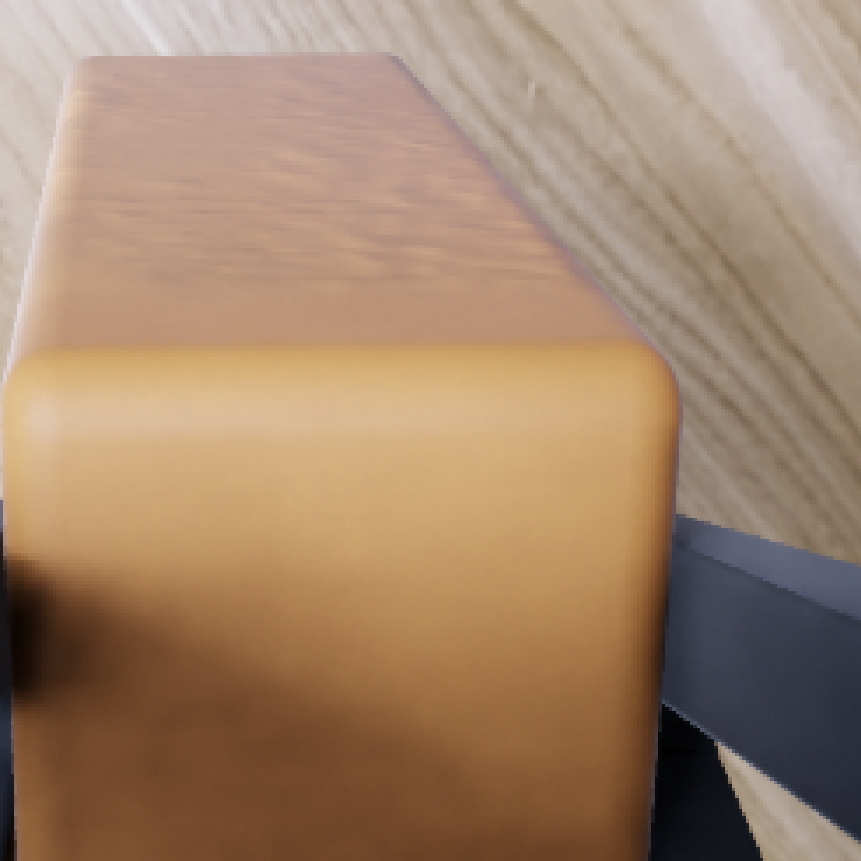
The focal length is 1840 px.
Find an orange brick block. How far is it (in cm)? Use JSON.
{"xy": [327, 484], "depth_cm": 9.9}
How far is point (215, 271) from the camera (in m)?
0.12
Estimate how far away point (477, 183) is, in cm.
13.8
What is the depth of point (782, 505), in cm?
45.4
